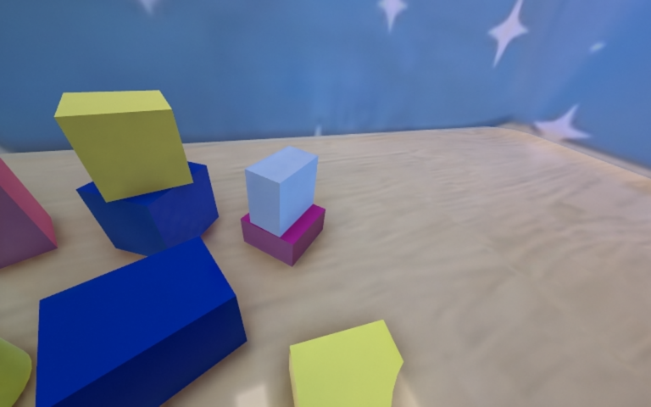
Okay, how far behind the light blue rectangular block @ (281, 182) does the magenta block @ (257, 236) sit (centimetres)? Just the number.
2.4
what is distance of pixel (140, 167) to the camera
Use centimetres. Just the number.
8.1
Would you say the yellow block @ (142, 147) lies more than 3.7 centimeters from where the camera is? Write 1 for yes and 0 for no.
1
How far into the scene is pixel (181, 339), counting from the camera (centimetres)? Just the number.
5.6
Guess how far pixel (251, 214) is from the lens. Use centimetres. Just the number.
10.1
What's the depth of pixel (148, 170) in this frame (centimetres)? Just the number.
8.3
